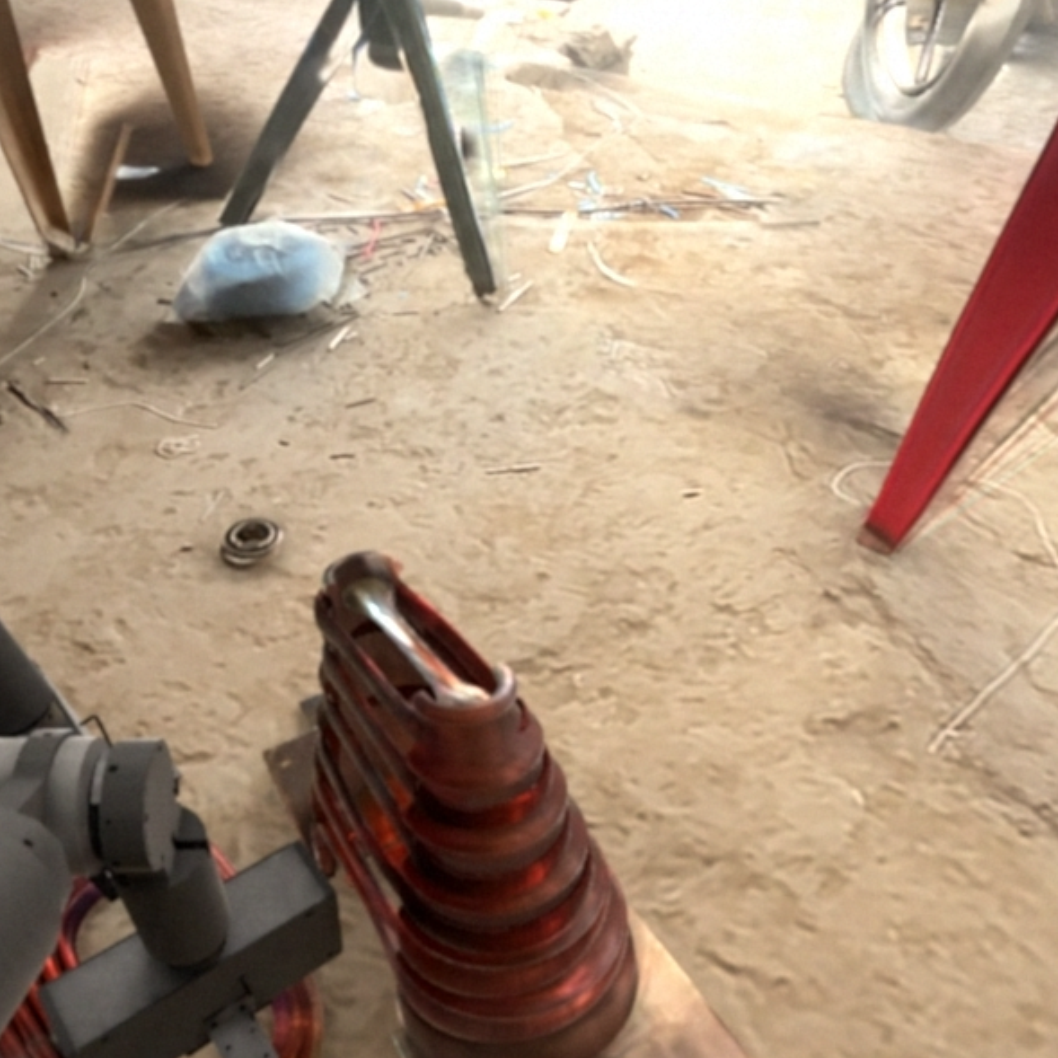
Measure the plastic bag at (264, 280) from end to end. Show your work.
True span ≈ 19.6 cm
Endpoints: (181, 280), (339, 280)
Span in pixels = 339 - 181 = 158 px
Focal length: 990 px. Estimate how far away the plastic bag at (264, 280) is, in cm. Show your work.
Distance from the camera = focal length · true span / span in pixels = 990 · 19.6 / 158 = 122.8 cm
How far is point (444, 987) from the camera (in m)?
0.530
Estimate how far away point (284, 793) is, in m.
0.758
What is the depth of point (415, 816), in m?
0.497
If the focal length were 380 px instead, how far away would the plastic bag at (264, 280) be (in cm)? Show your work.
Distance from the camera = focal length · true span / span in pixels = 380 · 19.6 / 158 = 47.1 cm
